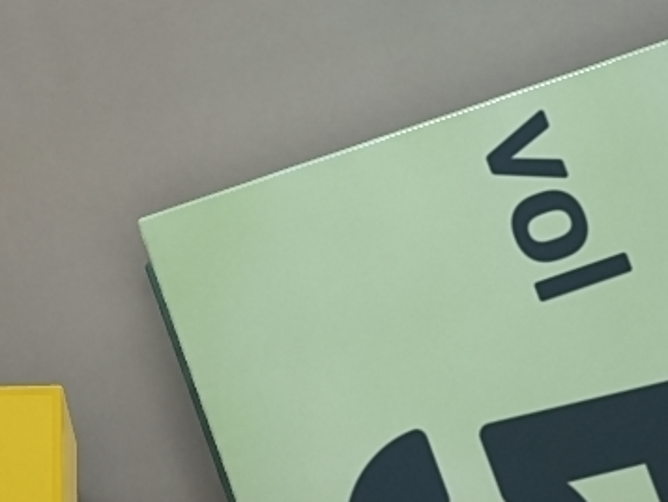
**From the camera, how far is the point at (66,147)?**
37.0 in

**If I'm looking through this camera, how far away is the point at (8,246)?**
36.8 in

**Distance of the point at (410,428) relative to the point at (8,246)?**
4.0 in

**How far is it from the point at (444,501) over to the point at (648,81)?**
3.7 in

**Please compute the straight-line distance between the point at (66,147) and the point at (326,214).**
2.7 in

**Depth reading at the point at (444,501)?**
34.8 in

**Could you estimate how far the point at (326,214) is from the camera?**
35.4 in

